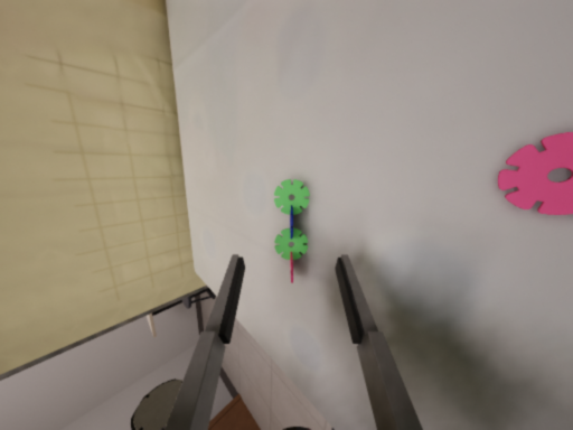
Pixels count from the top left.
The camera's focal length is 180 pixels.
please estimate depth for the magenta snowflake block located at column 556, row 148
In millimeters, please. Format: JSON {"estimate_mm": 73}
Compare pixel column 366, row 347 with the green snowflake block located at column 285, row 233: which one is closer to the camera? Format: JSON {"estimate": "pixel column 366, row 347"}
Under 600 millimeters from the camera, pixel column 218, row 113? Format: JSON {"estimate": true}
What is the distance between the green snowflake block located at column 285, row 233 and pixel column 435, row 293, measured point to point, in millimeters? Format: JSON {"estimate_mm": 115}
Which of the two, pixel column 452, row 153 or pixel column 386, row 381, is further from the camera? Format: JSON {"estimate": "pixel column 452, row 153"}
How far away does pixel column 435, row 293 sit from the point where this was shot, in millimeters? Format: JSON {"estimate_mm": 112}
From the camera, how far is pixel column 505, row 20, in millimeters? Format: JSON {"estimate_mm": 78}
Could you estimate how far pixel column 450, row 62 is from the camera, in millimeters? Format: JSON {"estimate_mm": 92}
